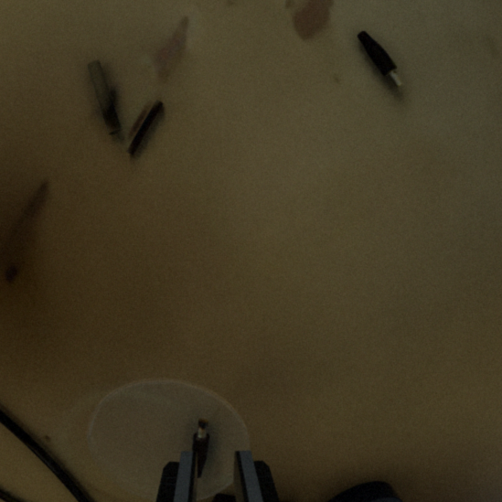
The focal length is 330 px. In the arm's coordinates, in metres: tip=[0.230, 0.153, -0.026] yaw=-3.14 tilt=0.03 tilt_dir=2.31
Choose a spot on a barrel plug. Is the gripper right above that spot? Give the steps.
Barrel plug: pixel (200, 441)
Where the gripper would land: (212, 420)
Error right in the picture ≈ -0.007 m
Error up in the picture ≈ -0.008 m
Picture right, in the arm's axes = (cos(yaw), sin(yaw)) = (cos(-3.14), sin(-3.14)) = (-1.000, -0.002)
Picture up, in the arm's axes = (-sin(yaw), cos(yaw)) = (0.002, -1.000)
Move = error right · picture right + error up · picture up = -0.007 · (-1.000, -0.002) + (-0.008) · (0.002, -1.000) = (0.007, 0.008) m
New position = tip + move = (0.230, 0.153) + (0.007, 0.008) = (0.237, 0.161) m
Length of the move = √(0.007² + 0.008²) = 0.011 m
Lined up (within 0.02 m)? 0.011 < 0.02, so yes
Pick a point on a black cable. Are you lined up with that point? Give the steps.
Black cable: pixel (49, 461)
Where the gripper would land: (212, 420)
Error right in the picture ≈ -0.102 m
Error up in the picture ≈ -0.040 m
Picture right, in the arm's axes = (cos(yaw), sin(yaw)) = (cos(-3.14), sin(-3.14)) = (-1.000, -0.002)
Picture up, in the arm's axes = (-sin(yaw), cos(yaw)) = (0.002, -1.000)
Move = error right · picture right + error up · picture up = -0.102 · (-1.000, -0.002) + (-0.040) · (0.002, -1.000) = (0.102, 0.040) m
New position = tip + move = (0.230, 0.153) + (0.102, 0.040) = (0.332, 0.193) m
Length of the move = √(0.102² + 0.040²) = 0.110 m
Lined up (within 0.02 m)? 0.110 ≥ 0.02, so no
